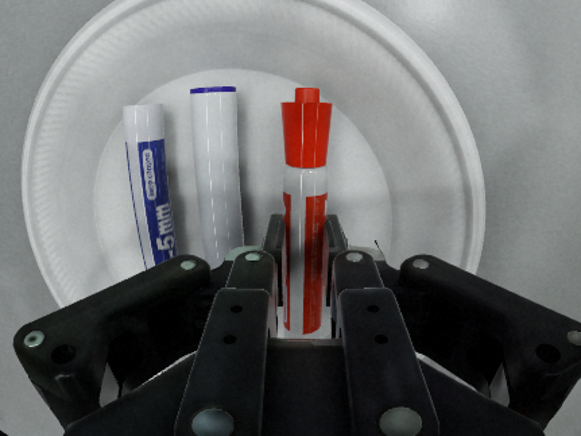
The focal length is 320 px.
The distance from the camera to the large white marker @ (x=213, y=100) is 0.11 m.
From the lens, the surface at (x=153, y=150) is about 0.12 m away.
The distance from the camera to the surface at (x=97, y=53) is 0.10 m.
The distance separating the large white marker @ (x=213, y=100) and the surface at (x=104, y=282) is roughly 0.12 m.
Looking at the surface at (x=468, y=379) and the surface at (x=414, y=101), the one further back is the surface at (x=414, y=101).
